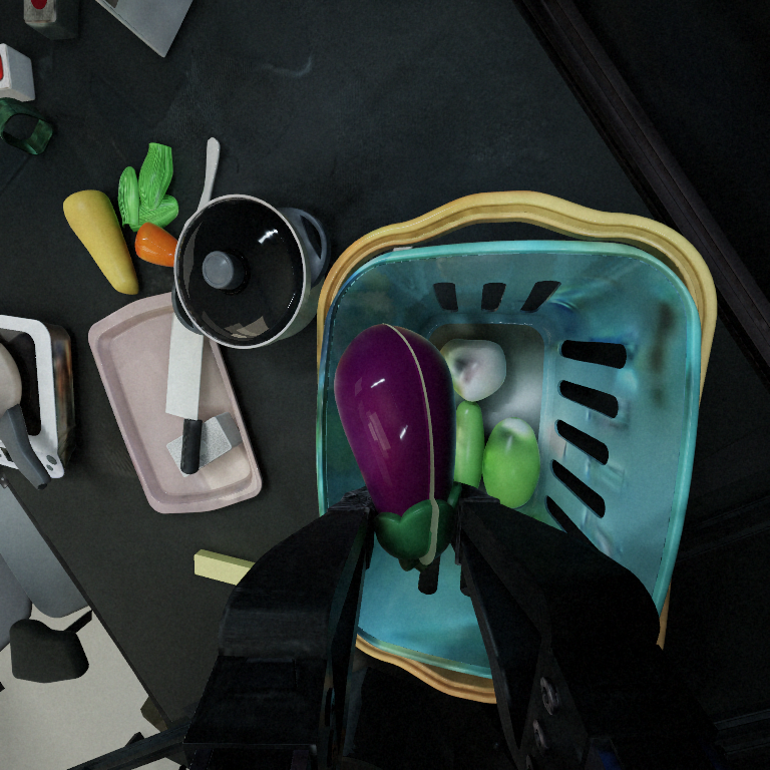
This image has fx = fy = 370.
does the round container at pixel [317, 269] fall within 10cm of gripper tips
no
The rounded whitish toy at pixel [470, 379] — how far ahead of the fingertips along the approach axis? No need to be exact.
13cm
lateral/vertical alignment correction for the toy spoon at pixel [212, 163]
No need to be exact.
left: 16cm and up: 15cm
